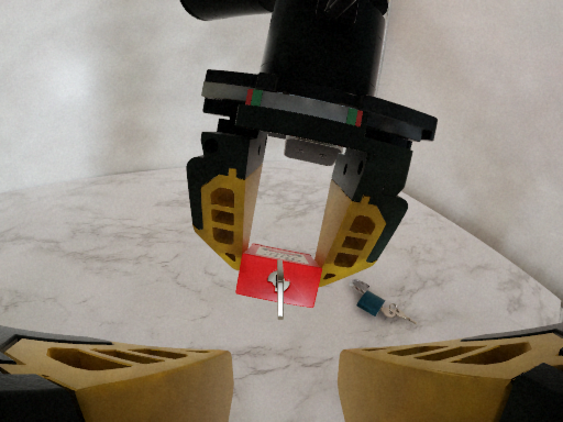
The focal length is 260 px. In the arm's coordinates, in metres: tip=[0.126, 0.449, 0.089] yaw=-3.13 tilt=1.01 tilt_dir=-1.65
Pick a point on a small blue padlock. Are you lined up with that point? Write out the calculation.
Small blue padlock: at (373, 303)
Where the gripper would land if it went straight down: below the image
Offset right in the image ≈ 0.112 m
Offset up in the image ≈ 0.135 m
Image right, in the arm's axes = (cos(yaw), sin(yaw)) = (cos(-3.13), sin(-3.13)) = (-1.000, -0.012)
Image up, in the arm's axes = (-sin(yaw), cos(yaw)) = (0.012, -1.000)
Move = offset right × image right + offset up × image up = 0.112 × (-1.000, -0.012) + 0.135 × (0.012, -1.000) = (-0.110, -0.136) m
New position = tip + move = (0.126, 0.449) + (-0.110, -0.136) = (0.016, 0.313) m
Length of the move = √((-0.110)² + (-0.136)²) = 0.175 m
Lined up (within 0.02 m)? 0.175 ≥ 0.02, so no
